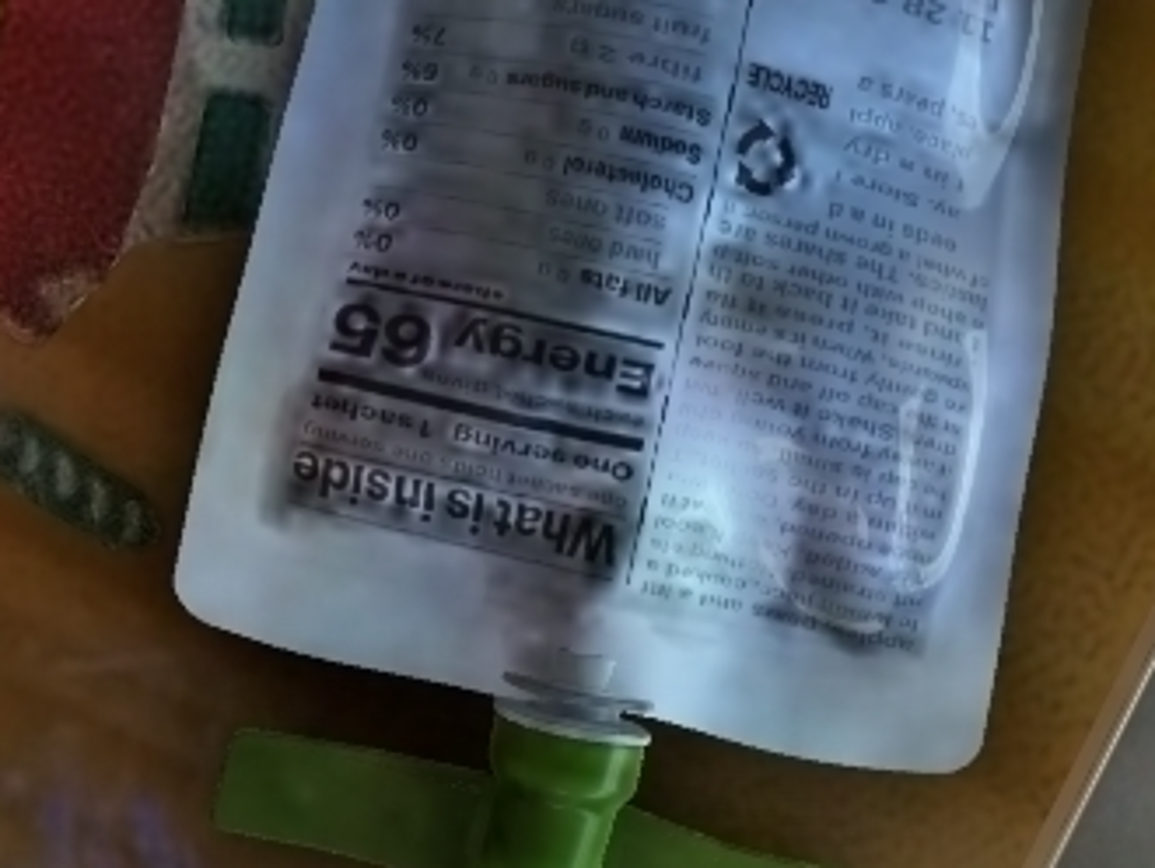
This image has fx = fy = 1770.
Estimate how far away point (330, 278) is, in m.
0.176
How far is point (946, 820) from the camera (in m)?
0.188
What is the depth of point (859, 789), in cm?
18.7
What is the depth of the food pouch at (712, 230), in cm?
17.8
